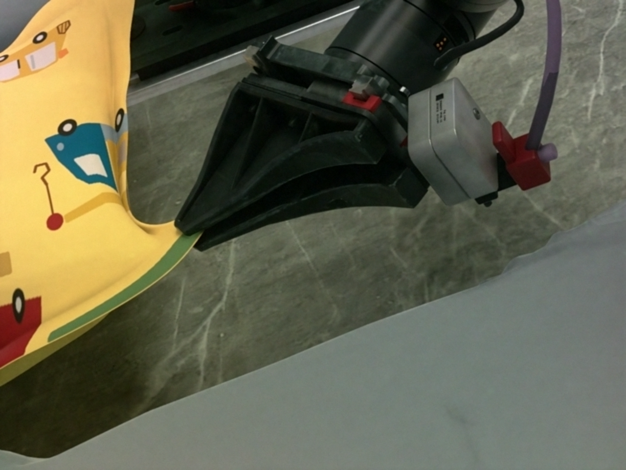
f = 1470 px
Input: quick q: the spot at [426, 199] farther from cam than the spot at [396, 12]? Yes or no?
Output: Yes.
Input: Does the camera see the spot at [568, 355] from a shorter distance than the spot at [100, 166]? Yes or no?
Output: Yes.
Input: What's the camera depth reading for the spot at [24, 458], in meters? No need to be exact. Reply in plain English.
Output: Somewhere near 0.67 metres.
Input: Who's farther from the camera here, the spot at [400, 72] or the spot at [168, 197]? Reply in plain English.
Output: The spot at [168, 197] is further.
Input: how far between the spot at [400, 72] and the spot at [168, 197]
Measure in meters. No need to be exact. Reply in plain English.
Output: My estimate is 0.29 metres.
